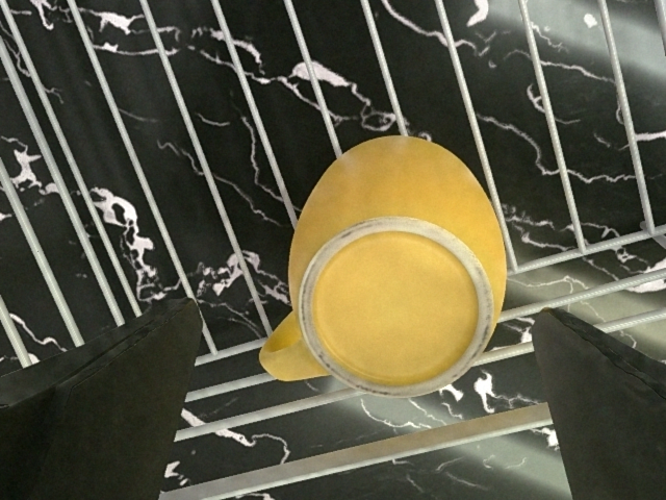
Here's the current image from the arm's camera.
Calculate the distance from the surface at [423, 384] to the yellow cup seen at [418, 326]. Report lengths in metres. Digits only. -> 0.018
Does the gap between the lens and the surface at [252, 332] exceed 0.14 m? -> yes
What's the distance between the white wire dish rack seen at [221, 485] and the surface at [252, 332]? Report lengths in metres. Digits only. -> 0.115
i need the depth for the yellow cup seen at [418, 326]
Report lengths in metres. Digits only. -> 0.177
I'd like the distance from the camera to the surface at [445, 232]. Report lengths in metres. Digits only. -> 0.166
